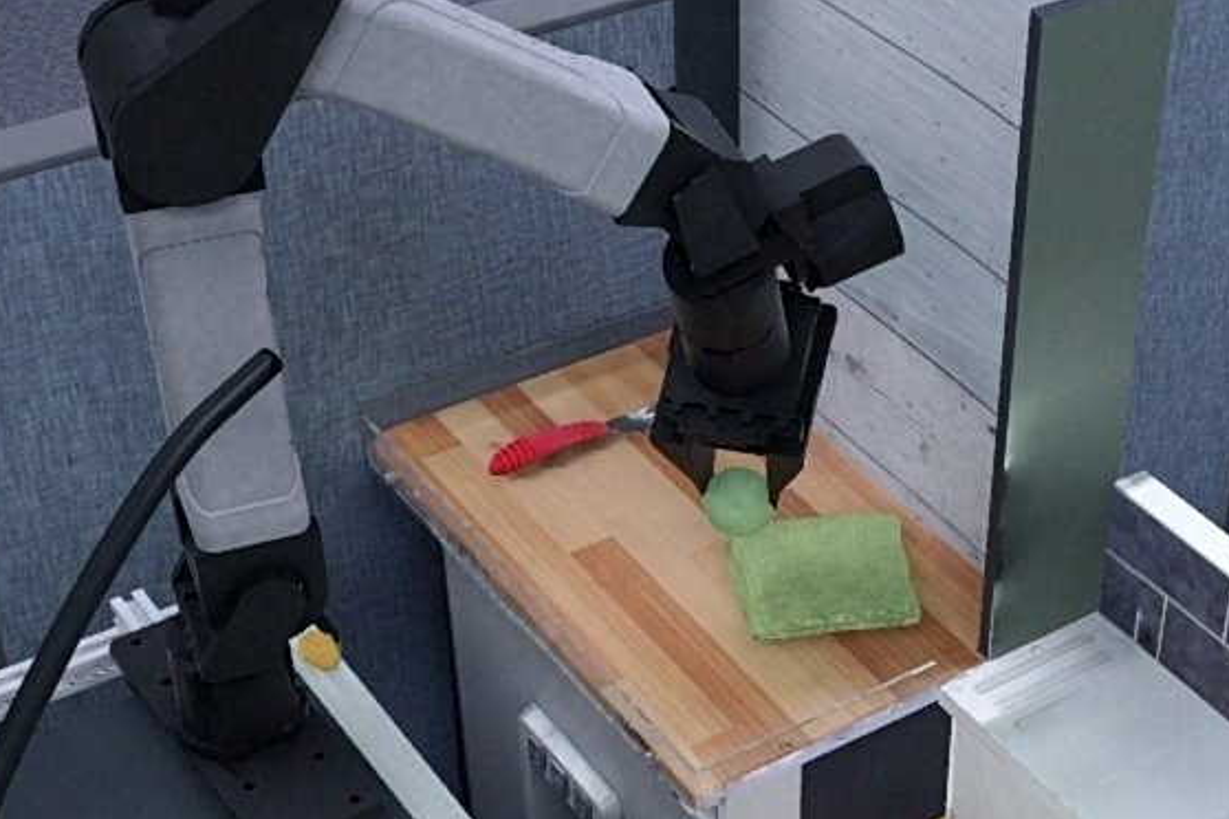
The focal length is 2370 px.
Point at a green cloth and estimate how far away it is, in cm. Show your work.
Pixel: (791, 569)
Edge pixels: (733, 584), (909, 565)
Size in the image = sqrt((909 - 733)^2 + (584 - 565)^2) = 177 px
Real size: about 10.7 cm
Depth = focal length * real size / size in the image = 2370 * 10.7 / 177 = 143.3 cm
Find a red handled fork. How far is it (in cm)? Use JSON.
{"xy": [498, 463], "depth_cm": 150.6}
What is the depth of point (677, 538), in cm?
147.2
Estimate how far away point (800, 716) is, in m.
1.35
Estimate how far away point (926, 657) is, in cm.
139.7
